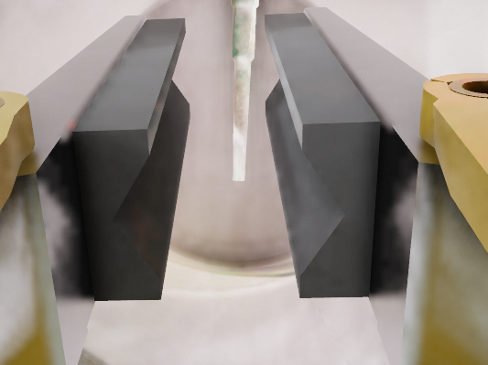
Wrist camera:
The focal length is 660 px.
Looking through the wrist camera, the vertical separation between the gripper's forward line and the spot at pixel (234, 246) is 5.8 cm down.
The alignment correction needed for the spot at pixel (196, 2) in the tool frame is 0.8 cm left and 0.5 cm up.
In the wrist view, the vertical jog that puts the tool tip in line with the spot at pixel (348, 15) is 0.5 cm up.
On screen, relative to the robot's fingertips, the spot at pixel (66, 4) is higher.
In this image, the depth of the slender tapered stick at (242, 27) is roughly 17.2 cm.
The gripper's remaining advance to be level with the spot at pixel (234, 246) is 3.5 cm.
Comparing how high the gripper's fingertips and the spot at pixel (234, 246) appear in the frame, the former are higher.
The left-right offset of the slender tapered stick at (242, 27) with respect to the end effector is 0.4 cm right.
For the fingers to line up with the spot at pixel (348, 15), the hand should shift 2.9 cm right.
